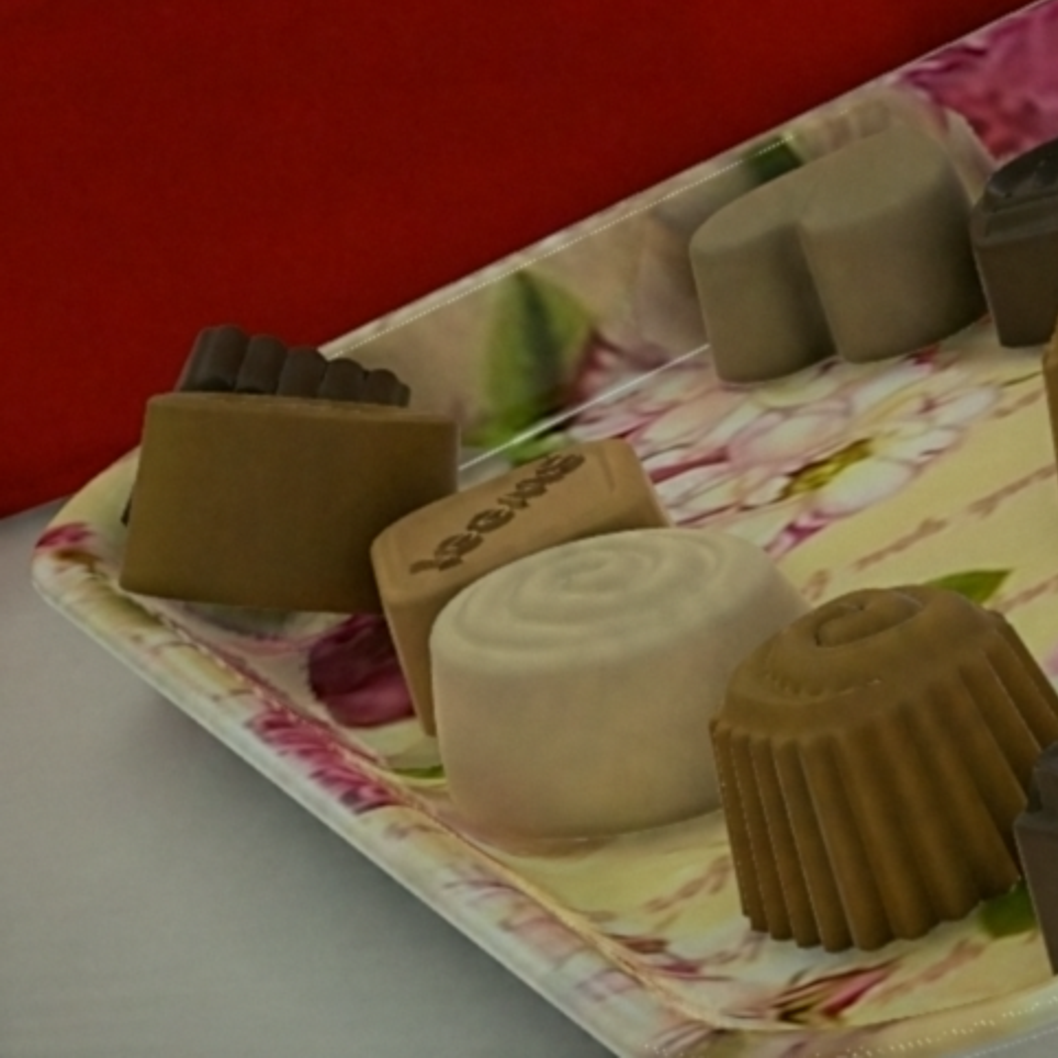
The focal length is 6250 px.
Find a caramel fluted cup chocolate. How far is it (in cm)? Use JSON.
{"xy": [822, 749], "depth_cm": 42.9}
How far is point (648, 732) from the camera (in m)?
0.467
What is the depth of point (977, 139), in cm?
59.1
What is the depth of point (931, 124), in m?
0.590
